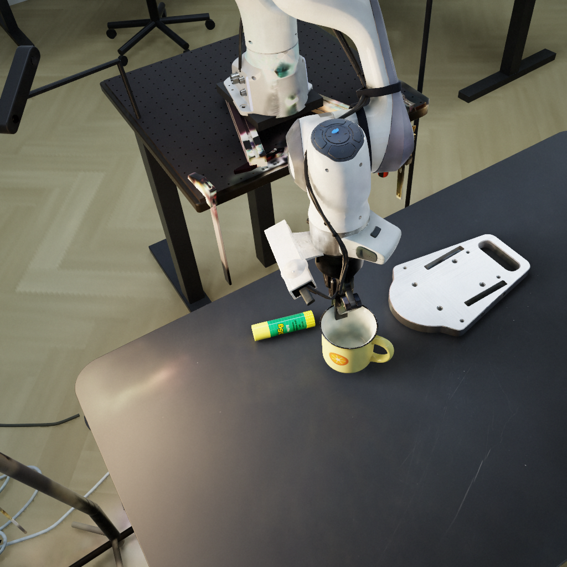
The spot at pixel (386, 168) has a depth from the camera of 86.9 cm.
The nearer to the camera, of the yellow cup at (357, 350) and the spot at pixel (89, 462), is the yellow cup at (357, 350).
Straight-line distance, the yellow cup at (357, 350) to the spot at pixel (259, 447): 22.0 cm.
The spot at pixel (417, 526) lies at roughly 86.3 cm from the camera.
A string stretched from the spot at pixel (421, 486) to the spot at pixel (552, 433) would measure 23.1 cm.
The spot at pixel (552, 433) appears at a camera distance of 94.3 cm.
